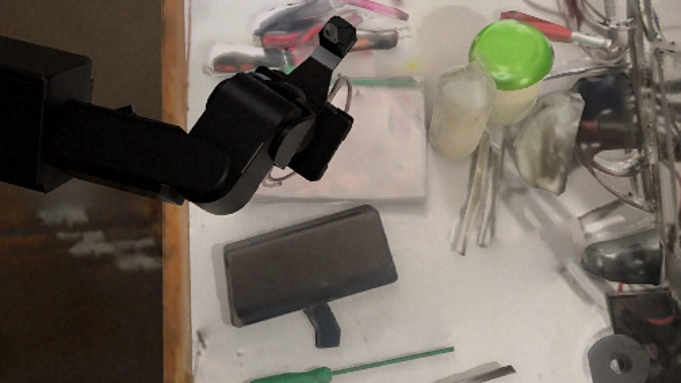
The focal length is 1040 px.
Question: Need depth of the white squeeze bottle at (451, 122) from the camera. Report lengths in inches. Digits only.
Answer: 42

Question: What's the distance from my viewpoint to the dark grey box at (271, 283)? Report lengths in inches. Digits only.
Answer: 41

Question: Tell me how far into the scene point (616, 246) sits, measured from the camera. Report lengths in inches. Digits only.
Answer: 42

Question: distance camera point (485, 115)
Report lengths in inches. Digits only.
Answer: 41

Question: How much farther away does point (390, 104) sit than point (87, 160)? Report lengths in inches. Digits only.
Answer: 12

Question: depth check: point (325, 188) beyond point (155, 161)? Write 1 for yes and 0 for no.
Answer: 1

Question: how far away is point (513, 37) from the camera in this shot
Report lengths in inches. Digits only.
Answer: 42

